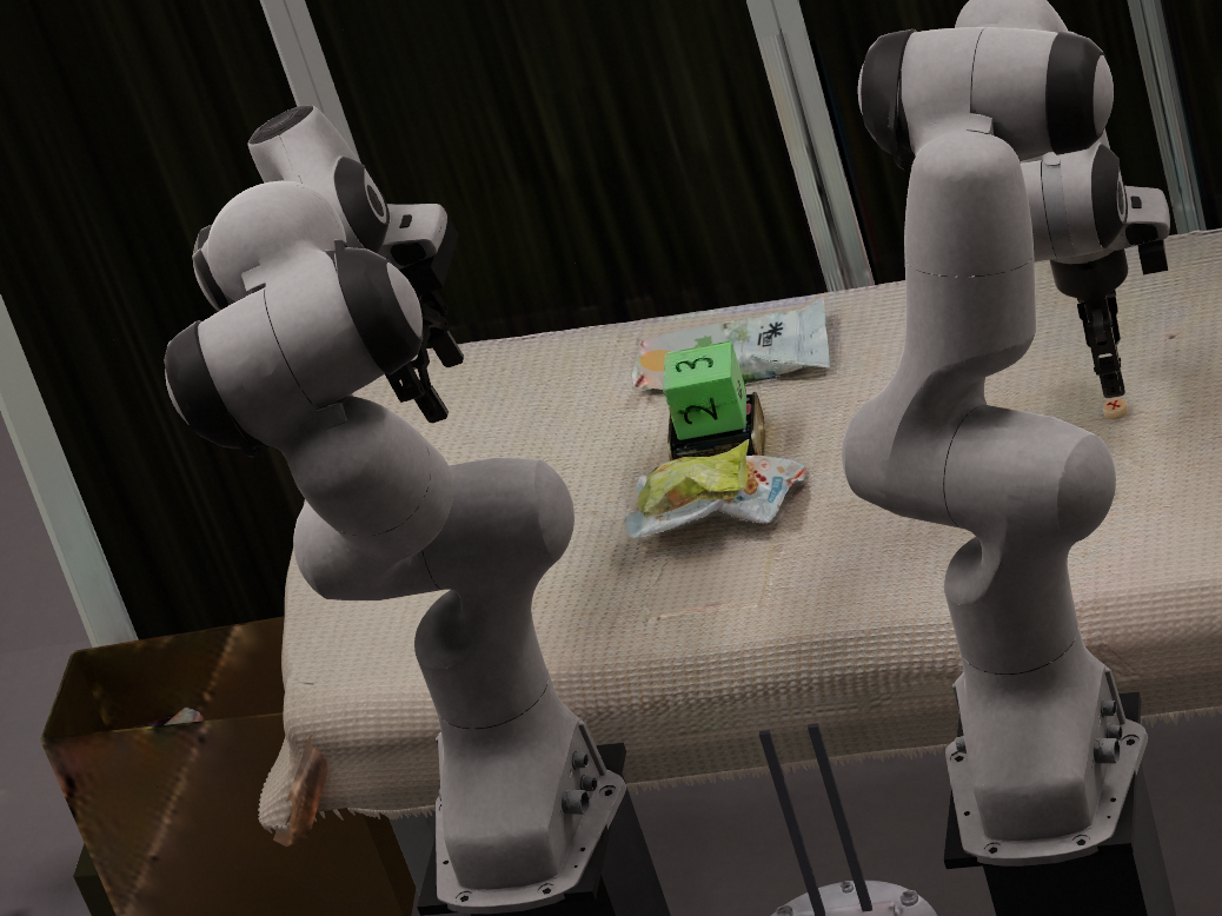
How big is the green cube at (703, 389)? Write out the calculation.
Actual size ≈ 9.3 cm
Edges: (696, 347), (712, 434)
Size in pixels = √((712 - 696)² + (434 - 347)²) = 88 px
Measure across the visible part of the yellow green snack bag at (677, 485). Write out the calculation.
Actual size ≈ 11.3 cm
Edges: (639, 496), (746, 467)
Size in pixels = √((746 - 639)² + (496 - 467)²) = 111 px
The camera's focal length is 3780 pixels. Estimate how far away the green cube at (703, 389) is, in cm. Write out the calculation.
Depth = focal length · actual size / size in pixels = 3780 · 9.3 / 88 = 399.5 cm
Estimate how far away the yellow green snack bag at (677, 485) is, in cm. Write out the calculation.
Depth = focal length · actual size / size in pixels = 3780 · 11.3 / 111 = 384.8 cm
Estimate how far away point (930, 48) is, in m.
3.221
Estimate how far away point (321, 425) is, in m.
3.125
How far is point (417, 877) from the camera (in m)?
3.995
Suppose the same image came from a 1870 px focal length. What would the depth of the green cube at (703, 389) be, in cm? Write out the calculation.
Depth = focal length · actual size / size in pixels = 1870 · 9.3 / 88 = 197.6 cm
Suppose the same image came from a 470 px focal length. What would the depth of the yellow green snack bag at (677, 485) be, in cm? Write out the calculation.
Depth = focal length · actual size / size in pixels = 470 · 11.3 / 111 = 47.8 cm
